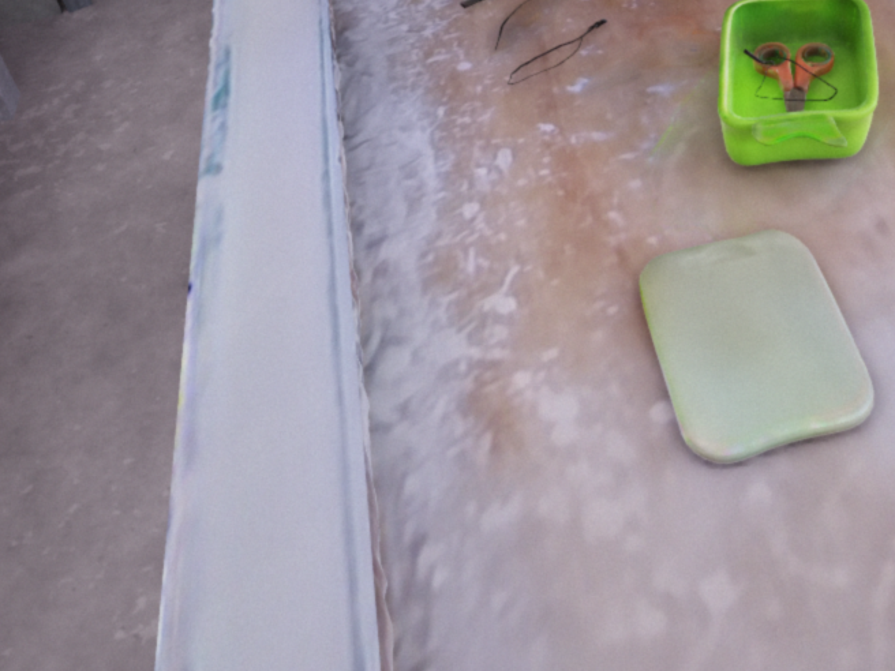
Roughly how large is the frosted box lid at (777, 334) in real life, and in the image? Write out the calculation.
Actual size ≈ 11.8 cm
Opposite edges: (661, 370), (842, 315)
Apparent size = sqrt((842 - 661)^2 + (370 - 315)^2) = 189 px
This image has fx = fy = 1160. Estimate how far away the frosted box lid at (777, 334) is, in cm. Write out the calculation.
Distance = focal length * actual size / apparent size = 1160 * 11.8 / 189 = 72.4 cm
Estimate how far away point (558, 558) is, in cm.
63.0
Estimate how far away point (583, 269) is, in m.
0.801
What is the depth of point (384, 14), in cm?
111.4
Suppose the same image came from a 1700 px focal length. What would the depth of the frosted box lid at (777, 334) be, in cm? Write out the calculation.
Distance = focal length * actual size / apparent size = 1700 * 11.8 / 189 = 106.1 cm
